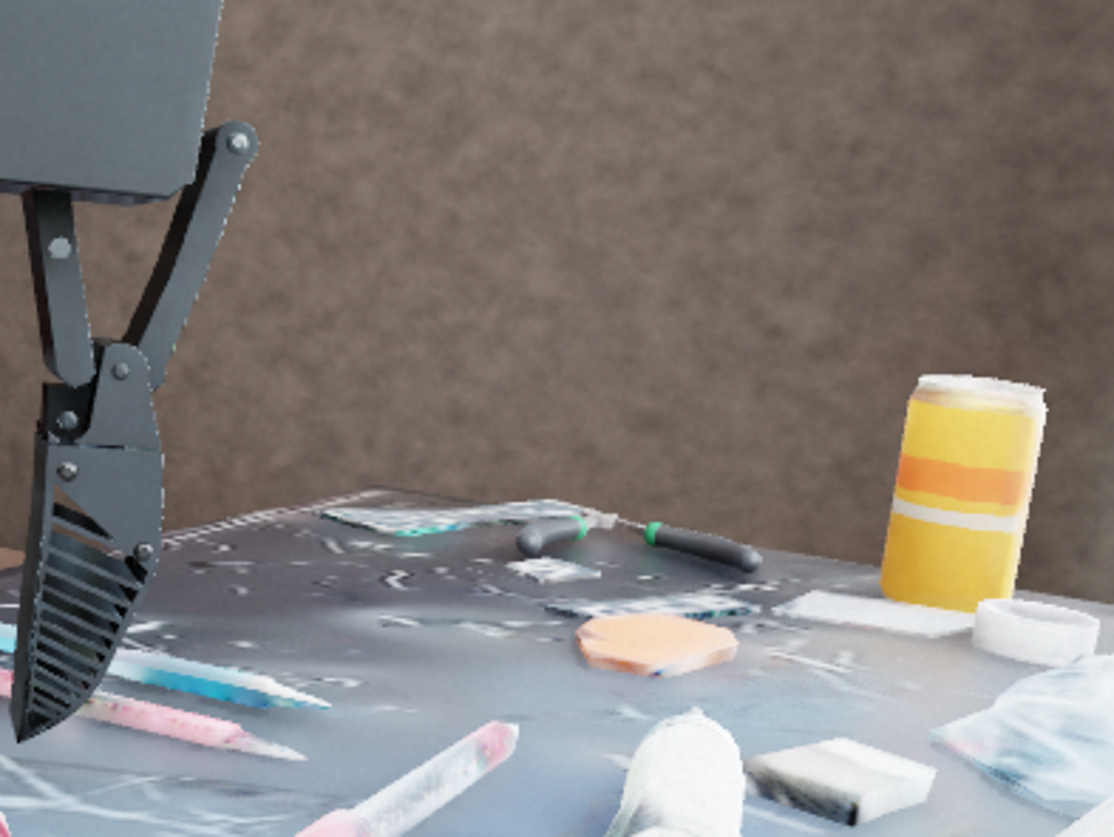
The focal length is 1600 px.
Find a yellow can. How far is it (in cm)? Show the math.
Position in the image: (945, 441)
Endpoints: (896, 482), (1028, 504)
Apparent span = √((1028 - 896)² + (504 - 482)²) = 134 px
Real span ≈ 5.3 cm
Distance from the camera = focal length · real span / apparent span = 1600 · 5.3 / 134 = 63.3 cm
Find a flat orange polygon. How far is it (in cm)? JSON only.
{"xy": [599, 639], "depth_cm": 53.2}
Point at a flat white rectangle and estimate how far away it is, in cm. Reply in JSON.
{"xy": [863, 608], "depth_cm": 64.2}
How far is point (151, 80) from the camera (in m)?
0.286
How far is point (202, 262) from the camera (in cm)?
31.1
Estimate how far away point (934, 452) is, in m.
0.651
